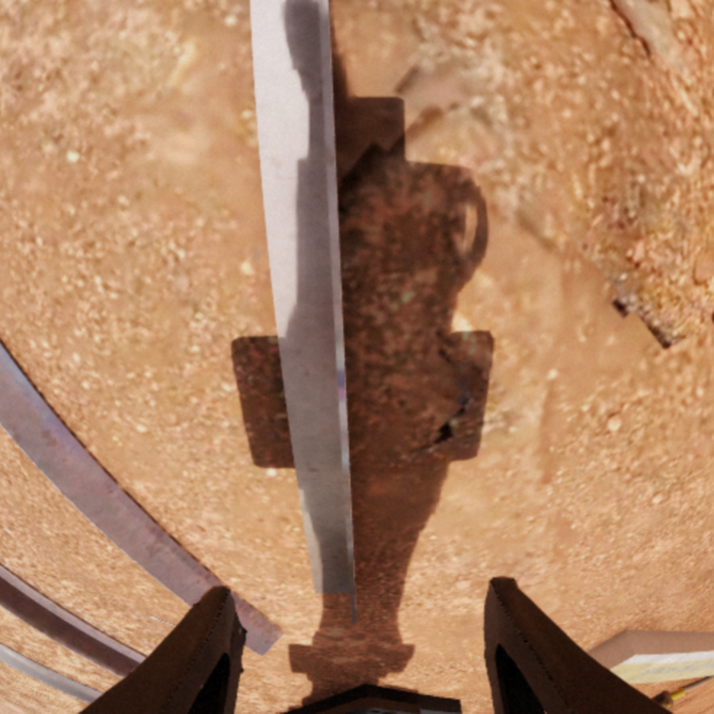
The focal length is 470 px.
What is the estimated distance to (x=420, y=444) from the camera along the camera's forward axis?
202 millimetres

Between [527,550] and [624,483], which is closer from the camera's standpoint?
[624,483]

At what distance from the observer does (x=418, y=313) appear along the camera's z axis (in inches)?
6.69

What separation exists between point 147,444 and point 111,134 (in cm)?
13.3

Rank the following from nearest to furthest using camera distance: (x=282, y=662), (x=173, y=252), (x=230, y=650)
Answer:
(x=230, y=650) < (x=173, y=252) < (x=282, y=662)

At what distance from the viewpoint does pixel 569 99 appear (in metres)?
0.13

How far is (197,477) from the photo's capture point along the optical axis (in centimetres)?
20.9

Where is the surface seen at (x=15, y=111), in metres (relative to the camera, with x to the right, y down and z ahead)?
(-0.123, -0.087, 0.121)

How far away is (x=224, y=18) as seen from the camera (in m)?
0.12

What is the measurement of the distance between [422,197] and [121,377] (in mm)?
138

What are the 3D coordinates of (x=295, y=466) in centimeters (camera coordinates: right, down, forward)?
(-2.7, 4.8, 20.2)

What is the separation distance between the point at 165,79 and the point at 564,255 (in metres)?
0.15

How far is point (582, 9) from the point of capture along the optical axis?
11.4 cm

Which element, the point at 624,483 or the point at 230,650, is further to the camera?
the point at 624,483

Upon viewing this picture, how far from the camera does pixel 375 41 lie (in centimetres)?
12.2

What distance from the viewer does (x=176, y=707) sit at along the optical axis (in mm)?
54

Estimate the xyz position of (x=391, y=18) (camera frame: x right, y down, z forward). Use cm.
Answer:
(1.1, -10.3, 11.8)

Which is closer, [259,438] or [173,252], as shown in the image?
[173,252]

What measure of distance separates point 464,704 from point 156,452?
444mm

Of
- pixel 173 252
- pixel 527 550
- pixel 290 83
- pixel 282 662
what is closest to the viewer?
pixel 290 83

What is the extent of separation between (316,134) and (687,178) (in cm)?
14.2

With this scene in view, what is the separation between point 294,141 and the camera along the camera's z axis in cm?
13.4

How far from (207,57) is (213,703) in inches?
6.68
